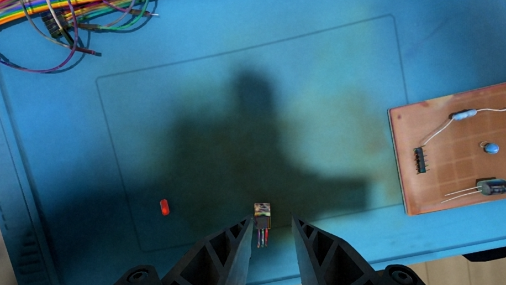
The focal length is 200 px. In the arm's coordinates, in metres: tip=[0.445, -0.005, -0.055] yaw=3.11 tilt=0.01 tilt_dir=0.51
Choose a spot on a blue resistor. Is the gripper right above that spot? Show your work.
Blue resistor: at (467, 113)
Where the gripper would land: (273, 209)
Offset right in the picture ~ 0.117 m
Offset up in the picture ~ 0.062 m
Picture right, in the arm's axes = (cos(yaw), sin(yaw)) = (cos(3.11), sin(3.11)) = (-1.000, 0.032)
Picture up, in the arm's axes = (-sin(yaw), cos(yaw)) = (-0.032, -1.000)
Move = offset right * picture right + offset up * picture up = 0.117 * (-1.000, 0.032) + 0.062 * (-0.032, -1.000) = (-0.119, -0.058) m
Goal = tip + move = (0.445, -0.005) + (-0.119, -0.058) = (0.326, -0.063) m
Length of the move = sqrt((-0.119)**2 + (-0.058)**2) = 0.132 m
Lined up (within 0.02 m)? 0.132 >= 0.02, so no
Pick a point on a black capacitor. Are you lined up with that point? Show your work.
Black capacitor: at (495, 185)
Where the gripper would land: (273, 209)
Offset right in the picture ~ 0.133 m
Offset up in the picture ~ 0.018 m
Picture right, in the arm's axes = (cos(yaw), sin(yaw)) = (cos(3.11), sin(3.11)) = (-1.000, 0.032)
Picture up, in the arm's axes = (-sin(yaw), cos(yaw)) = (-0.032, -1.000)
Move = offset right * picture right + offset up * picture up = 0.133 * (-1.000, 0.032) + 0.018 * (-0.032, -1.000) = (-0.134, -0.014) m
Goal = tip + move = (0.445, -0.005) + (-0.134, -0.014) = (0.311, -0.019) m
Length of the move = sqrt((-0.134)**2 + (-0.014)**2) = 0.135 m
Lined up (within 0.02 m)? 0.135 >= 0.02, so no
